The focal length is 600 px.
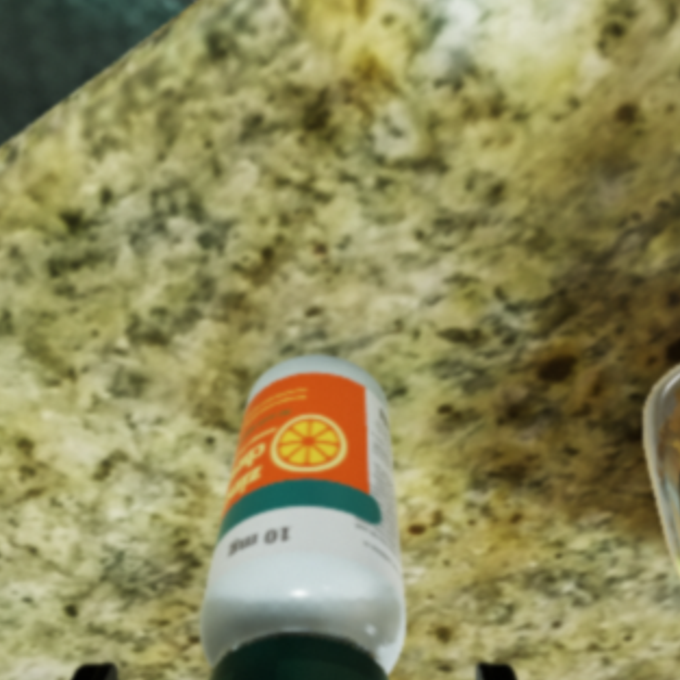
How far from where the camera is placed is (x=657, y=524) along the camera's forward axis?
0.25 metres

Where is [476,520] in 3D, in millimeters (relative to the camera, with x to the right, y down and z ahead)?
(55, 71, 253)

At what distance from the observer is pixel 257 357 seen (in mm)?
208

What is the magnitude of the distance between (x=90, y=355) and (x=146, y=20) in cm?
35.7

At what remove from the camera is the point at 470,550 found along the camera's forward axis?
0.26 meters

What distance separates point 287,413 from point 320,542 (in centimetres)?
4.5

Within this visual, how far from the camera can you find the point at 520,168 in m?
0.17

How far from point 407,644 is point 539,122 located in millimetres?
247

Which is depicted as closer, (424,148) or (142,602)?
(424,148)

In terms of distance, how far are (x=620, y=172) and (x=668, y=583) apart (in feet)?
0.65

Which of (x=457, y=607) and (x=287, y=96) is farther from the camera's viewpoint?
(x=457, y=607)

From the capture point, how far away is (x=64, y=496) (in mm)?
247

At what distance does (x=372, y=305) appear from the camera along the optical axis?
0.20m

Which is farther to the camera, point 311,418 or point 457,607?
point 457,607

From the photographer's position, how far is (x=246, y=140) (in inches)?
6.47

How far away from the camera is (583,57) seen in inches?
5.90

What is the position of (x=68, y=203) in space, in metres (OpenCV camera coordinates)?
(-0.080, -0.041, 0.176)
